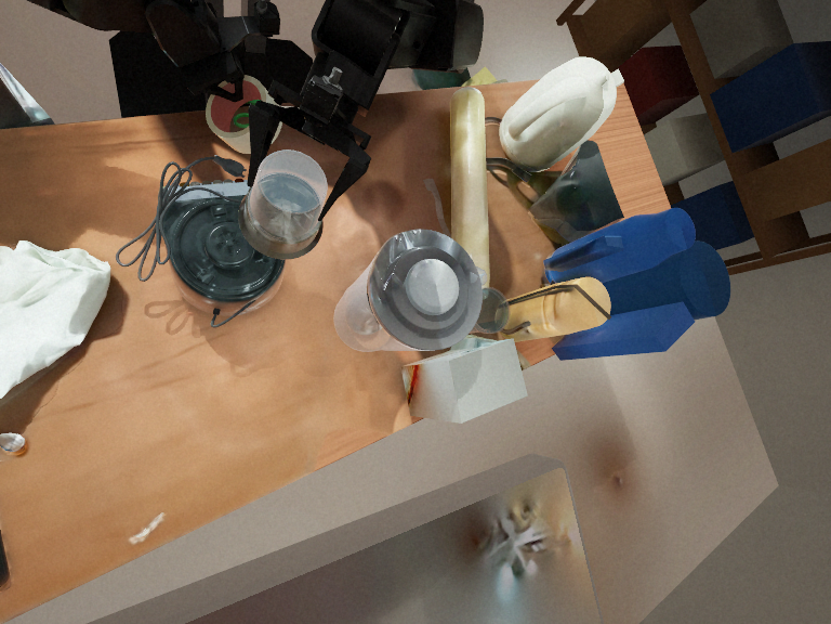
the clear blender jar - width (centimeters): 13
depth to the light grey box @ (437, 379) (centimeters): 59
